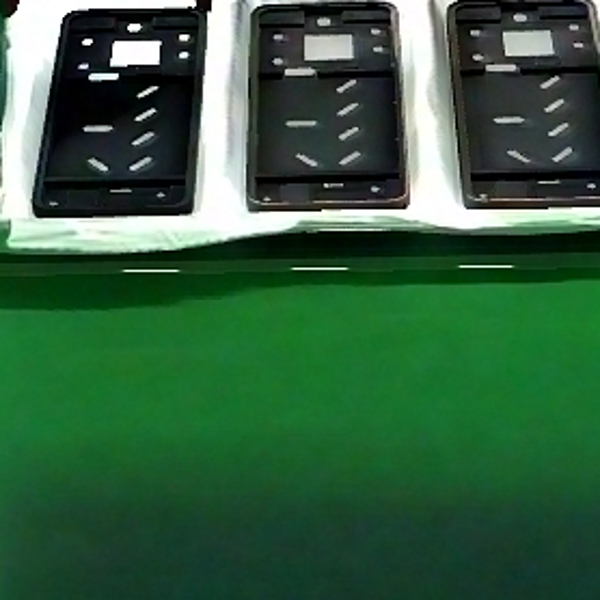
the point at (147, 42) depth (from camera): 1.156 metres
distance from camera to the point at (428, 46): 1.126 metres
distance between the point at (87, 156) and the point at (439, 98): 0.169 metres
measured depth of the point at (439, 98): 1.093 metres
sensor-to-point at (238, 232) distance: 1.021 metres
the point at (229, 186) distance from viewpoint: 1.049 metres
